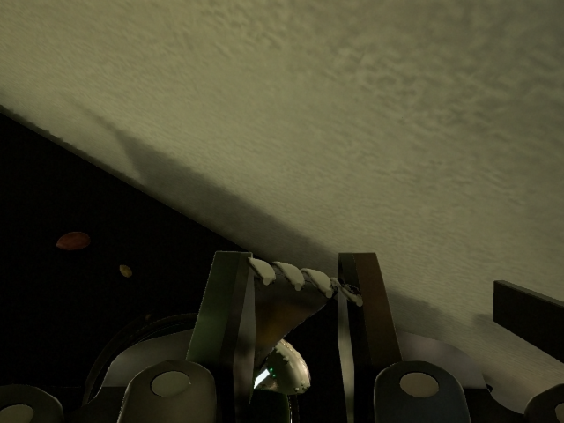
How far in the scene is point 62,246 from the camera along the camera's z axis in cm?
37.4

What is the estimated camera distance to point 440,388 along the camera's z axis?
0.273 ft

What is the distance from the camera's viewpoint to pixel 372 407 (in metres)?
0.089

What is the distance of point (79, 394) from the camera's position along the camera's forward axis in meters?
0.280

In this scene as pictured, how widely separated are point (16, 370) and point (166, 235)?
0.366 ft

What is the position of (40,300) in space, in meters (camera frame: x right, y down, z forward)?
(-0.139, 0.051, 0.372)

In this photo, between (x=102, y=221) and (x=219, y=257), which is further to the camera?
(x=102, y=221)

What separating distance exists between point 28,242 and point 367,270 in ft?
1.010

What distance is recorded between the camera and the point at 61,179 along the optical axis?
1.273ft

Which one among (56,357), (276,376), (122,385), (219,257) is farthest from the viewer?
(56,357)

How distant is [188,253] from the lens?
38.9 centimetres

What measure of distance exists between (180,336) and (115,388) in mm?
15

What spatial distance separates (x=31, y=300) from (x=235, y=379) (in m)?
0.307

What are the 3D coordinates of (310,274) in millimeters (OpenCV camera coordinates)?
(5, 11, 113)

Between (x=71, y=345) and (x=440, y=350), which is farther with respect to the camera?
(x=71, y=345)

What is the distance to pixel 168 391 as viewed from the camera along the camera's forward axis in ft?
0.275

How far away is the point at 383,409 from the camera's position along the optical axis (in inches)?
3.14
